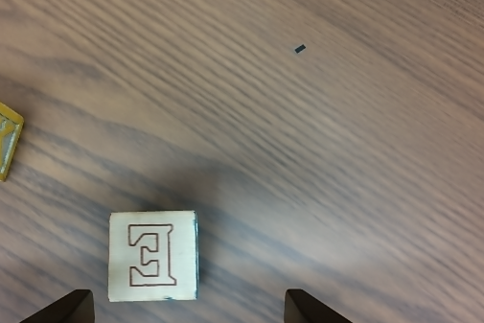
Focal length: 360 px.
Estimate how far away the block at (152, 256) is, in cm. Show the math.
Physical span: about 3.0 cm
Endpoints: (108, 257), (198, 255)
Span in pixels = sqrt((198 - 108)^2 + (257 - 255)^2) = 90 px
Depth = focal length * physical span / span in pixels = 360 * 3.0 / 90 = 12.0 cm
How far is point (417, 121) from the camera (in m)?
0.16
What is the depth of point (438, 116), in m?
0.16
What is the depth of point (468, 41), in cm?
16.9
